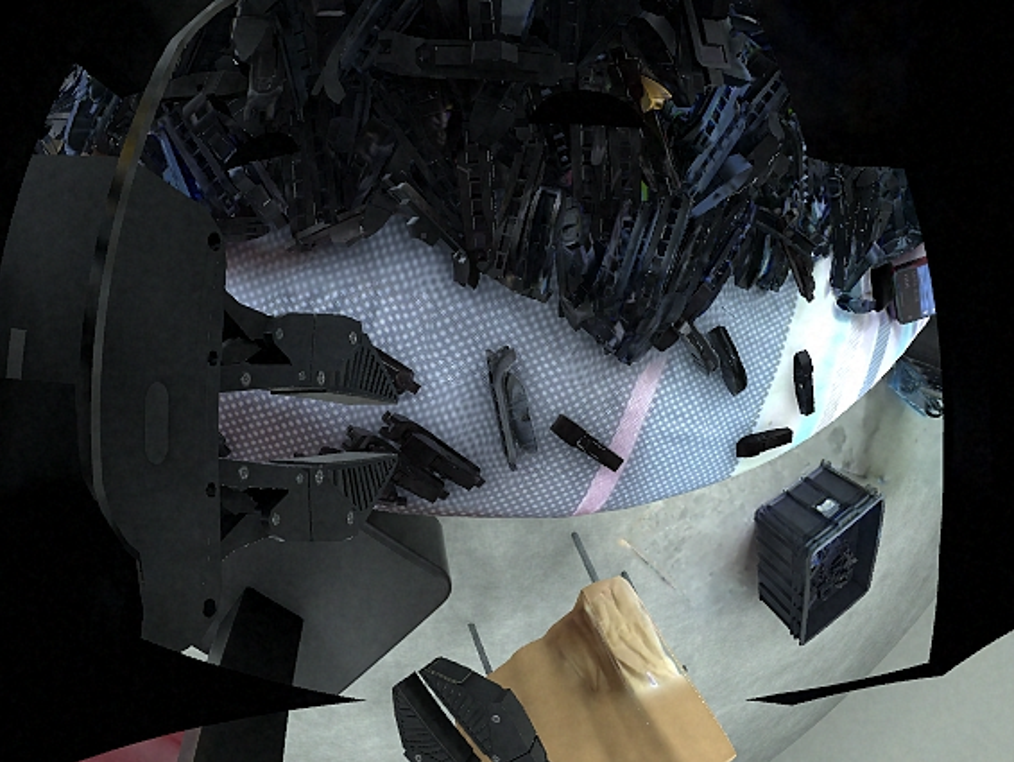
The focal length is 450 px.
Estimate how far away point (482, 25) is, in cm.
12.9
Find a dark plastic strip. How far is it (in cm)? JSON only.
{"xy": [497, 363], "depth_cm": 25.3}
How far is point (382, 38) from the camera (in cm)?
11.1
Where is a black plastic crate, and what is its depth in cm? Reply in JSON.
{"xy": [794, 578], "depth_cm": 136.2}
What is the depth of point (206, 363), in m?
0.068
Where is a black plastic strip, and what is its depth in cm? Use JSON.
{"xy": [685, 255], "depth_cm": 23.5}
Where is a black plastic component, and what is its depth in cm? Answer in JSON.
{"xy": [561, 424], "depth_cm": 28.4}
